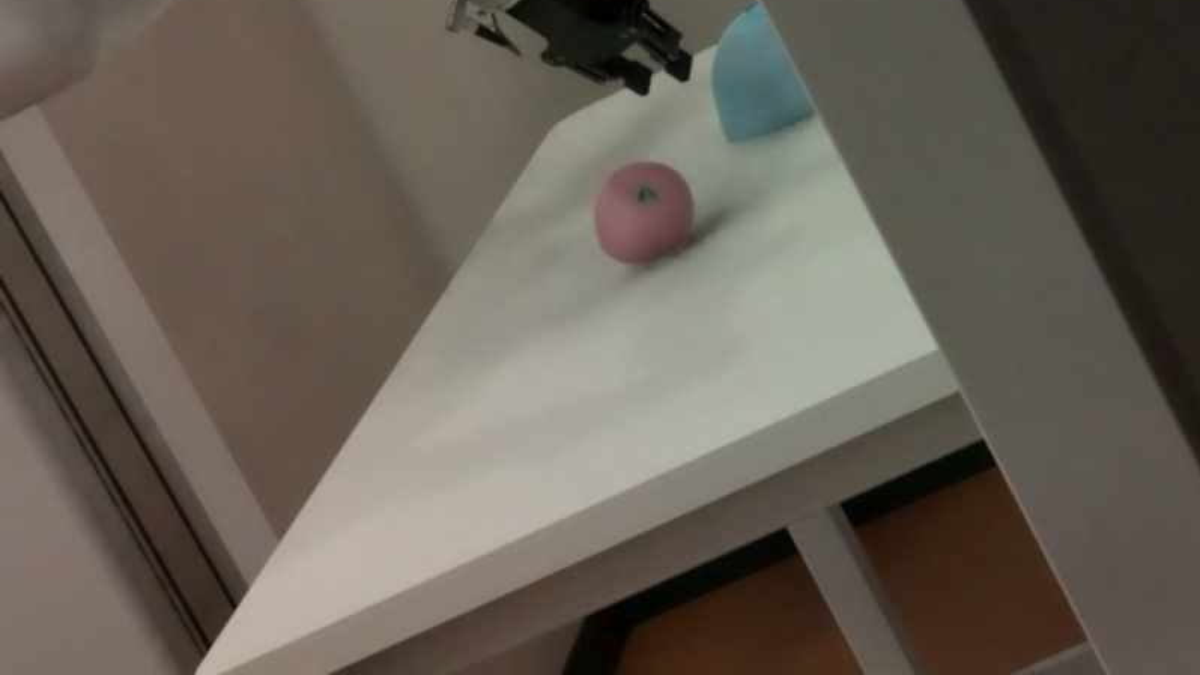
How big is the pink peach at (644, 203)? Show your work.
Physical size ≈ 6.7 cm
Endpoints: (644, 160), (644, 264)
Size in the image = 264 − 160 = 104 px
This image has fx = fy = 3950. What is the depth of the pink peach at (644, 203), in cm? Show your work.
Depth = focal length × physical size ÷ size in the image = 3950 × 6.7 ÷ 104 = 254.5 cm
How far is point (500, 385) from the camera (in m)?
2.423
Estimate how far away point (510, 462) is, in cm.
222.4
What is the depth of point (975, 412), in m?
1.274
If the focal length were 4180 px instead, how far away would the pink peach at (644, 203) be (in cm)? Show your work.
Depth = focal length × physical size ÷ size in the image = 4180 × 6.7 ÷ 104 = 269.3 cm
